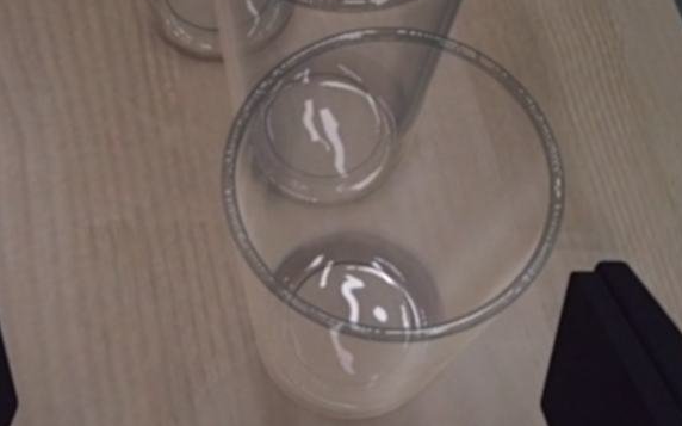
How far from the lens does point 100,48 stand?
0.939ft

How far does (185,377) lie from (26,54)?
0.131 meters

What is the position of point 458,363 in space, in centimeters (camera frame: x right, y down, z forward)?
(3.6, 4.7, 25.0)

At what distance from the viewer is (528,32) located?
0.983ft

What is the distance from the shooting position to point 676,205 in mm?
276

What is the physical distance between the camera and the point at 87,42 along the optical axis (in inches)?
11.30

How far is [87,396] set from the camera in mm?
237

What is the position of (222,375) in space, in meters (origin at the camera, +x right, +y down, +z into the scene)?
(-0.037, 0.050, 0.243)

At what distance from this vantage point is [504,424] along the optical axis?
0.797 feet

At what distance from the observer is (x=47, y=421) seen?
23.3cm

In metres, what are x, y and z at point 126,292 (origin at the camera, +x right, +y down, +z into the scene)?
(-0.068, 0.026, 0.251)

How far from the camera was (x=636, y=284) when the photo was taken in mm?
96

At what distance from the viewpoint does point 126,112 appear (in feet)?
0.908
